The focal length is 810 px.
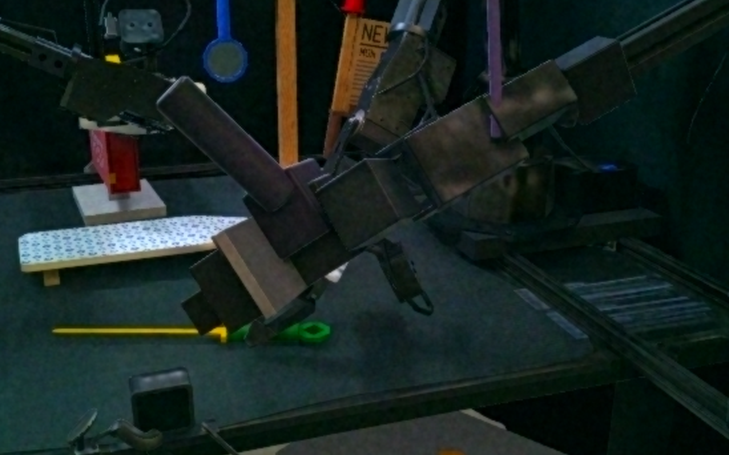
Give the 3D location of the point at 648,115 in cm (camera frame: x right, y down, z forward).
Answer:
(37.4, -14.8, 106.9)

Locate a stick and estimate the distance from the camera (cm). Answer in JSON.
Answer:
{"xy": [333, 133], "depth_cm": 124.4}

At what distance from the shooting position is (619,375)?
777 millimetres

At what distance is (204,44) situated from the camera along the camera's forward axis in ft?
4.26

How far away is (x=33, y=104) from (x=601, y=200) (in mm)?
849

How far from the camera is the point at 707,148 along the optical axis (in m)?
0.94

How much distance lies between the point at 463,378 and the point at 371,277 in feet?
0.80

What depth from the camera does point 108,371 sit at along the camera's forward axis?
736 millimetres

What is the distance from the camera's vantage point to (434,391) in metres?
0.71

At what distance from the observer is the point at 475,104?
43.5cm

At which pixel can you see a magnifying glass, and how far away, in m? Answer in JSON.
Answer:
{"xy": [226, 68], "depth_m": 1.169}

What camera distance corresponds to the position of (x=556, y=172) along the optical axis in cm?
106.4

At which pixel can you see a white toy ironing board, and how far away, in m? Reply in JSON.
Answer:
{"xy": [121, 236], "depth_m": 0.968}

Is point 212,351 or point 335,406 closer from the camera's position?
point 335,406

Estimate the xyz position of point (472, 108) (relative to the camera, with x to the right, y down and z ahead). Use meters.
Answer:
(0.058, -0.064, 0.434)

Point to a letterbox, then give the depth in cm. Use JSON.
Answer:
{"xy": [111, 160], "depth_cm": 108.0}

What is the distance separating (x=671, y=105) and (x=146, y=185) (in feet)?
2.48

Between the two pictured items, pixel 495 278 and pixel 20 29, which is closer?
pixel 495 278

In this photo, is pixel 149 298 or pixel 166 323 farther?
pixel 149 298

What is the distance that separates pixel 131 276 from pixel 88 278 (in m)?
0.05

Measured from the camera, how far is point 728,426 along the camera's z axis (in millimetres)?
626
